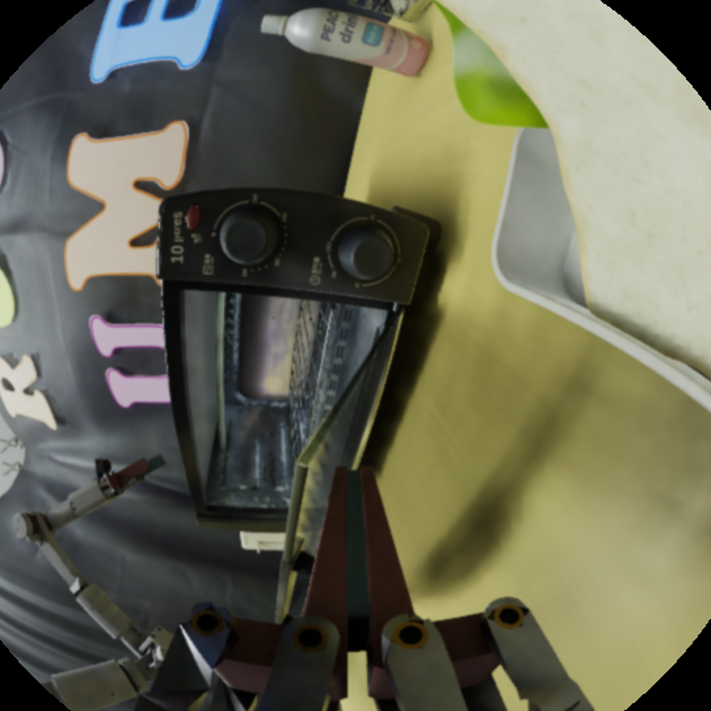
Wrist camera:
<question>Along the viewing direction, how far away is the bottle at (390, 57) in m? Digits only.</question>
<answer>0.231</answer>
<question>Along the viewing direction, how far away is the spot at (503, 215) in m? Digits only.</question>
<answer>0.095</answer>
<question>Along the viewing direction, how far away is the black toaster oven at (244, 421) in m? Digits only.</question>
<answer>0.452</answer>
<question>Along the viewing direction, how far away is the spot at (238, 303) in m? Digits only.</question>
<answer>0.408</answer>
